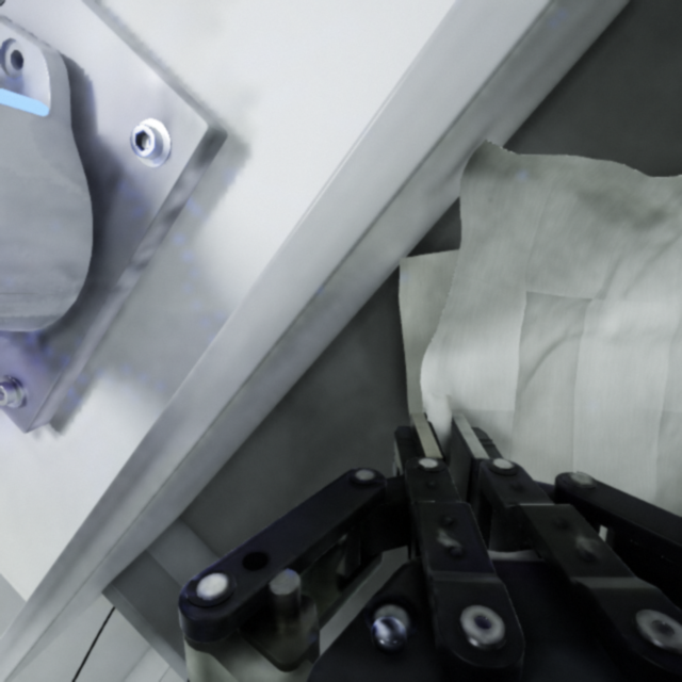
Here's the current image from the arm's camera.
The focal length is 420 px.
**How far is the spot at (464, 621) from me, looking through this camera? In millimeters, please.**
about 61 millimeters

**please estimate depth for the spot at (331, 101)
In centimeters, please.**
about 19.5 centimeters

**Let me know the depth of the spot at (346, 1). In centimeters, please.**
about 18.4 centimeters

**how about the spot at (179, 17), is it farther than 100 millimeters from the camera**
yes

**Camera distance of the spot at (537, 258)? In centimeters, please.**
about 16.9 centimeters

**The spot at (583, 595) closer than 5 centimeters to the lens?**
no

